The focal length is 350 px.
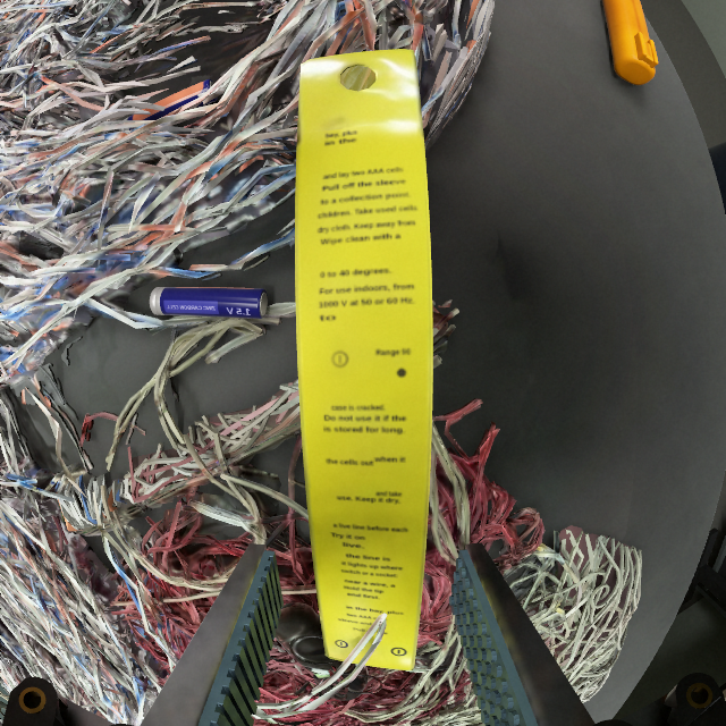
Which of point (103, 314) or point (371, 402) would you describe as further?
point (103, 314)

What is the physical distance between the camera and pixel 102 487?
0.119m

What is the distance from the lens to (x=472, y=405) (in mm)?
123

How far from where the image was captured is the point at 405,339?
77 millimetres

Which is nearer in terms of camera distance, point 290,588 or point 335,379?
point 335,379

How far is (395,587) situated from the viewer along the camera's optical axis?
88mm

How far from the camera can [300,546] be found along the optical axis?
5.22 inches

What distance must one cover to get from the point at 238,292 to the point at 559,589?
189mm

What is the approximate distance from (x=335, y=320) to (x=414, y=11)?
0.329ft

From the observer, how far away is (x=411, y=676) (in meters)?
0.132

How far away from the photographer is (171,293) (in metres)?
0.110

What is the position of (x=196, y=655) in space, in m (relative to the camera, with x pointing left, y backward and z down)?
(0.032, -0.047, 0.057)

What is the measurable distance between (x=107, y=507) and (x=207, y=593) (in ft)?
0.182

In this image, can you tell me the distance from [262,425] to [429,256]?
0.263 feet

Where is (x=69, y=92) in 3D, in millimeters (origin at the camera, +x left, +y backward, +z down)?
(124, -80, -114)

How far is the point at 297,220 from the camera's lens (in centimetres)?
7.6

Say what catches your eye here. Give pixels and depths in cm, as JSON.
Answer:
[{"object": "yellow printed strip", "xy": [379, 268], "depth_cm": 7.5}, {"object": "tangled wire coil", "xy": [209, 177], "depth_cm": 8.1}, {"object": "blue battery", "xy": [194, 301], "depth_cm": 11.0}, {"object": "orange-yellow pen", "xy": [629, 67], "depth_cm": 8.9}]
